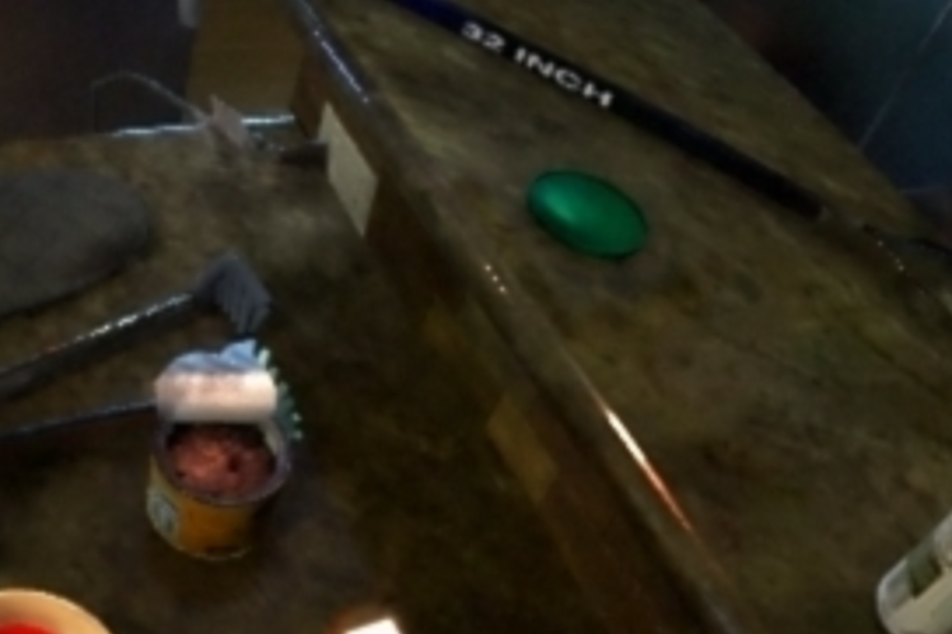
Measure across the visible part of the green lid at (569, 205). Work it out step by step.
Physical size ~ 8.6 cm
Opposite edges: (529, 185), (643, 243)
Size in pixels = sqrt((643 - 529)**2 + (243 - 185)**2) = 128 px
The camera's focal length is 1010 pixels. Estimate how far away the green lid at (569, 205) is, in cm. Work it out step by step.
Depth = focal length * physical size / size in pixels = 1010 * 8.6 / 128 = 67.9 cm
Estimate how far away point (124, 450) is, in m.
0.624
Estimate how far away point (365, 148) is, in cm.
82.4
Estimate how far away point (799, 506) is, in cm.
54.5
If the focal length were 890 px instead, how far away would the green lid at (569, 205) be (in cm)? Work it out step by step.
Depth = focal length * physical size / size in pixels = 890 * 8.6 / 128 = 59.8 cm
